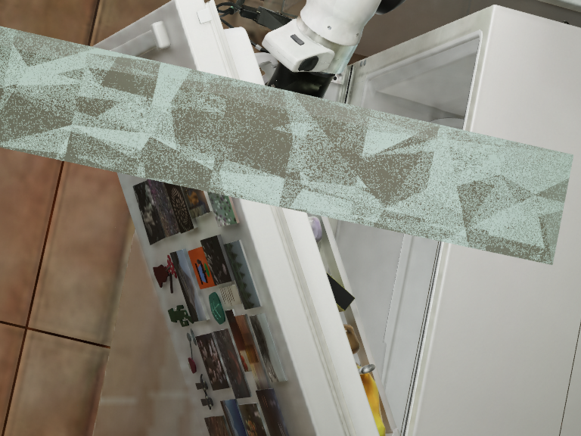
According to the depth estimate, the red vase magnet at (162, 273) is 444 cm from the camera.
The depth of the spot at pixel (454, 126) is 464 cm.
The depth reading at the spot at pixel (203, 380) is 442 cm.
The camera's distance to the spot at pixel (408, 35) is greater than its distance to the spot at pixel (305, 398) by 147 cm.
